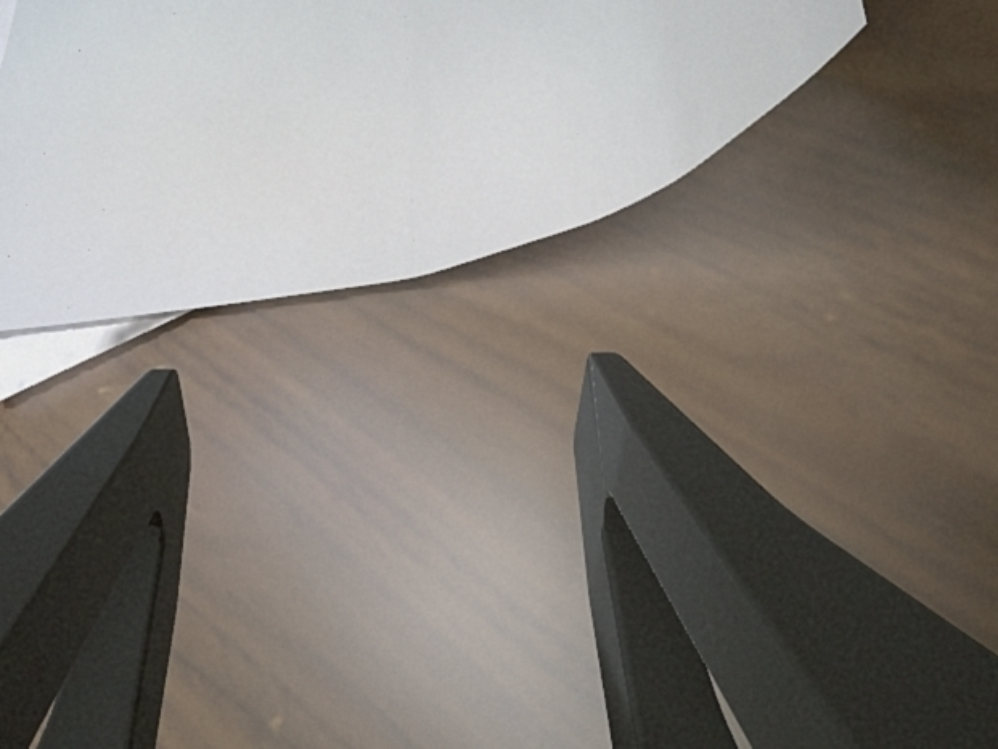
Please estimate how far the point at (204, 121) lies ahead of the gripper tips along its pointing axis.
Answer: The point at (204, 121) is 16.6 cm ahead.
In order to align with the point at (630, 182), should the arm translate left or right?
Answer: Looks like right.
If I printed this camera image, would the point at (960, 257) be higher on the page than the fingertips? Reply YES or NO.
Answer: YES.
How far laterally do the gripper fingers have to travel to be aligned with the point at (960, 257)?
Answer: It comes to 9.9 cm right.
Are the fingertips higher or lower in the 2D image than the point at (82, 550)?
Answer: The fingertips are higher in the 2D image.
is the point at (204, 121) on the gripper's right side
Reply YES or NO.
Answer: NO
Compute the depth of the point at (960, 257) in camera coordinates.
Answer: About 17.0 cm.
